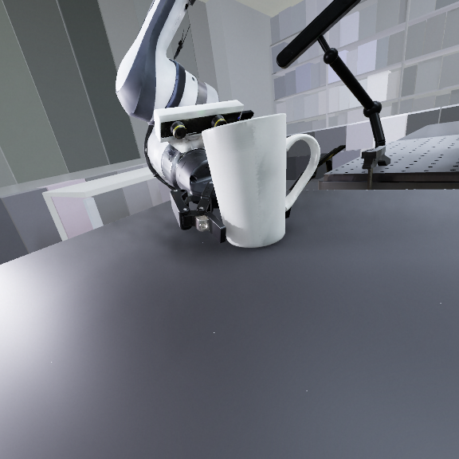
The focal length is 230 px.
The white mug at pixel (239,146) measures 4.5 inches across.
The white mug at pixel (239,146) sits 8.0 inches from the camera.
